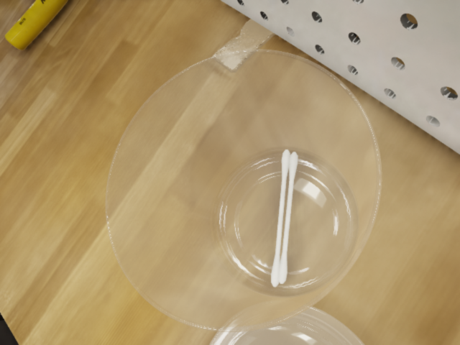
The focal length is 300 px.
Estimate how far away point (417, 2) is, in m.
0.108
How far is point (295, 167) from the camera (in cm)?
16.5
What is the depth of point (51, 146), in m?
0.269
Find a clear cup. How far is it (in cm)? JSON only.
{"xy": [216, 179], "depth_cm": 17.6}
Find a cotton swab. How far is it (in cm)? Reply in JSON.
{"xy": [274, 275], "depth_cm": 15.6}
